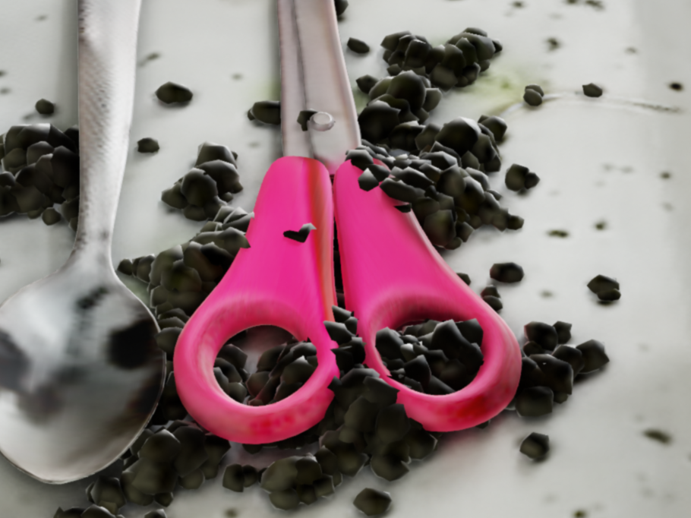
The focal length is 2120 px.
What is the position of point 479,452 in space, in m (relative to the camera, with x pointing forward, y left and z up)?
(0.376, -0.024, -0.034)

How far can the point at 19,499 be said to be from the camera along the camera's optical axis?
0.370 meters

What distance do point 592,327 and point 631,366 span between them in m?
0.011

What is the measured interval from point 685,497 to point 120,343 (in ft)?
0.347

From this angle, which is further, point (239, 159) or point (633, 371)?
point (239, 159)

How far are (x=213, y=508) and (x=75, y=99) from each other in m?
0.109

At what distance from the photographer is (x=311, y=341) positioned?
383 mm

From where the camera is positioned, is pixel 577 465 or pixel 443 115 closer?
pixel 577 465

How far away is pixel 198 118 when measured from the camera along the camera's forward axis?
0.434m

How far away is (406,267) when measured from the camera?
1.296ft

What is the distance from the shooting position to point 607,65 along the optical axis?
17.48 inches

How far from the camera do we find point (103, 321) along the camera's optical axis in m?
0.393

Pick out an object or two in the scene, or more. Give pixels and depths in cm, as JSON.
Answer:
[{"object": "pink handled scissors", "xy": [420, 283], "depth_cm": 39.2}, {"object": "small steel spoon", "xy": [81, 367], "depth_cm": 38.6}]

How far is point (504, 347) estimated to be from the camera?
38.1cm

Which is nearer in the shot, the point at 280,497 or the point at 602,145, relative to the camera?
the point at 280,497

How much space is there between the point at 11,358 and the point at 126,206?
49 mm

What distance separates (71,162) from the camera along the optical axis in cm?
41.7

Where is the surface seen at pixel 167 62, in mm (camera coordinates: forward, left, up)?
(446, 37, 41)
